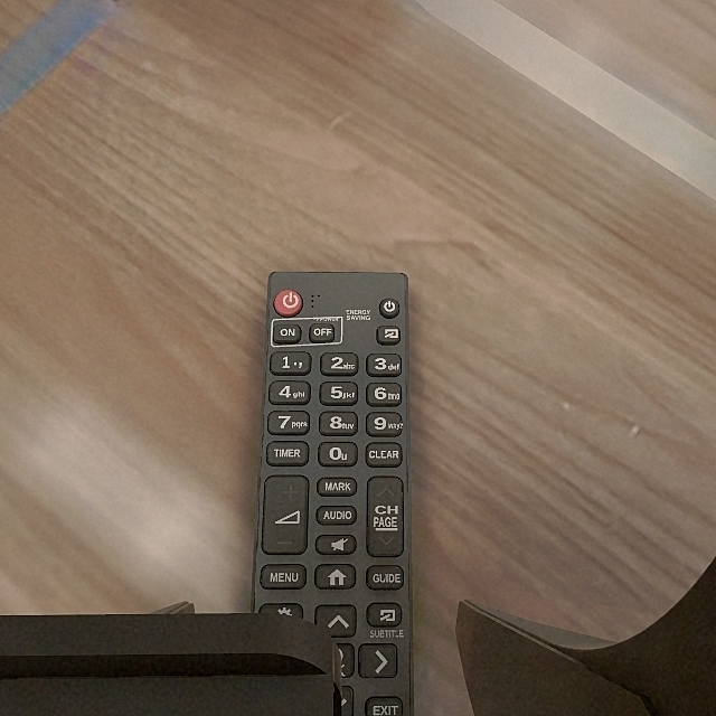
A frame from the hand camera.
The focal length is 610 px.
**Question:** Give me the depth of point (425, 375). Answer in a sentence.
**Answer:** The distance between the lens and point (425, 375) is 7.6 inches.

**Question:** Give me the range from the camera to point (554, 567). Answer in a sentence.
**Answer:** Relative to the camera, point (554, 567) sits at a depth of 7.1 inches.

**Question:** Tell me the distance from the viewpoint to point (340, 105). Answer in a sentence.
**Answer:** Measured from the camera, point (340, 105) is 8.4 inches away.

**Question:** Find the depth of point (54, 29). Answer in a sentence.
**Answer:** From the viewpoint of this photo, point (54, 29) is 8.5 inches away.

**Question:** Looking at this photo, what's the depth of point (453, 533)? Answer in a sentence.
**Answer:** The depth of point (453, 533) is 7.2 inches.

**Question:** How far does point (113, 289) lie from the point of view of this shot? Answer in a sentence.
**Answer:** Measured from the camera, point (113, 289) is 7.7 inches away.

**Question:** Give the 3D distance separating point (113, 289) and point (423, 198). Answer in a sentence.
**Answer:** Point (113, 289) and point (423, 198) are 4.2 inches apart.

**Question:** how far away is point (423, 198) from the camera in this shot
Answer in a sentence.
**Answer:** From where the picture was taken, point (423, 198) is about 8.1 inches away.

